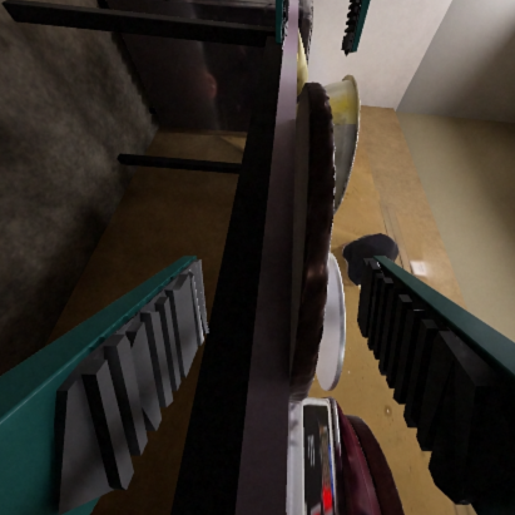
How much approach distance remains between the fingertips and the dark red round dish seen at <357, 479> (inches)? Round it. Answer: I'd say 5 inches.
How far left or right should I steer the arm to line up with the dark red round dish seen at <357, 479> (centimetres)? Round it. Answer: 9 centimetres to the right or so.
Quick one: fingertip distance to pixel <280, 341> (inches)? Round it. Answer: About 3 inches from pixel <280, 341>.
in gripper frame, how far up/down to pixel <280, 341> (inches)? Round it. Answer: Shift 2 inches down.
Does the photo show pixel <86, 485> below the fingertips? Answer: Yes.
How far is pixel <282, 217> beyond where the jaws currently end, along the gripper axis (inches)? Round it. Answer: 4 inches from the fingertips.
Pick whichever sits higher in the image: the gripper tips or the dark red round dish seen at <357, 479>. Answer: The gripper tips are higher in the image.
